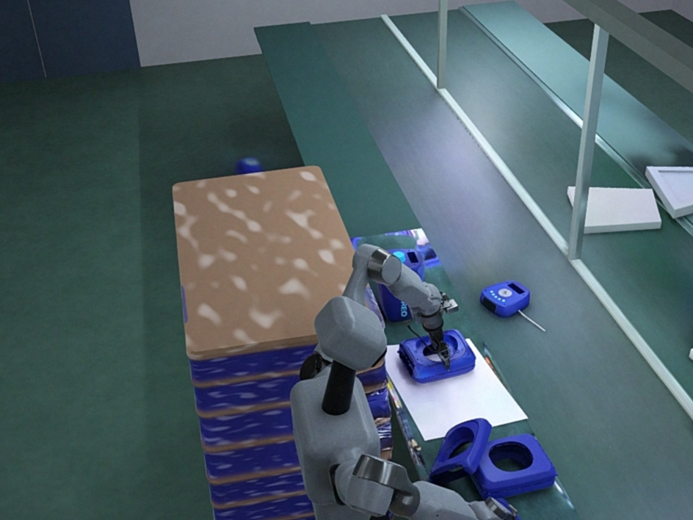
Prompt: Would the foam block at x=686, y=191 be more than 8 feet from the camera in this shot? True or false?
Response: True

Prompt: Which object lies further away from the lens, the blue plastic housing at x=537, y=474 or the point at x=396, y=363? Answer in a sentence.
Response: Out of the blue plastic housing at x=537, y=474 and the point at x=396, y=363, the one further from the camera is the point at x=396, y=363.

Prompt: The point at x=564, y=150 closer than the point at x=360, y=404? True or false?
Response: False

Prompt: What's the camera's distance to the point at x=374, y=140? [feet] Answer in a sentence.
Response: The z-distance from the camera to the point at x=374, y=140 is 15.0 feet.

